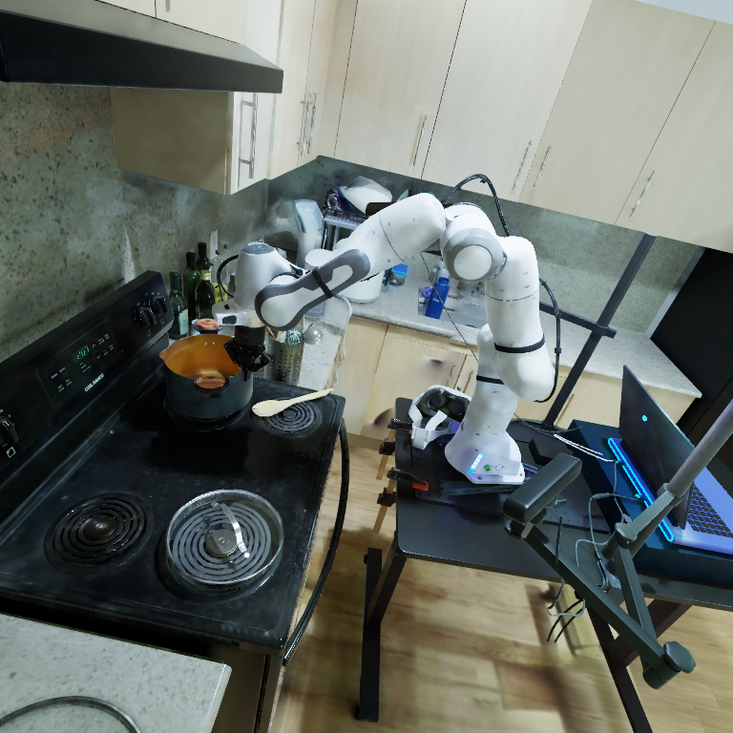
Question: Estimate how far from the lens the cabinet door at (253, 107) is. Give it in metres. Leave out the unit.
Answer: 1.04

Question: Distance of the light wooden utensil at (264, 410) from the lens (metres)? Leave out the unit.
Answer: 1.26

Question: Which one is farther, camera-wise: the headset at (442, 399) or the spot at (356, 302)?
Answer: spot at (356, 302)

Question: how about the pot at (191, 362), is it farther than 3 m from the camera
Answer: Nope

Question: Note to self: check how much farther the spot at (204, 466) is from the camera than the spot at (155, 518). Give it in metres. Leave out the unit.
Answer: 0.14

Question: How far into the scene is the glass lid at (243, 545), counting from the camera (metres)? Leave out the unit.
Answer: 0.85

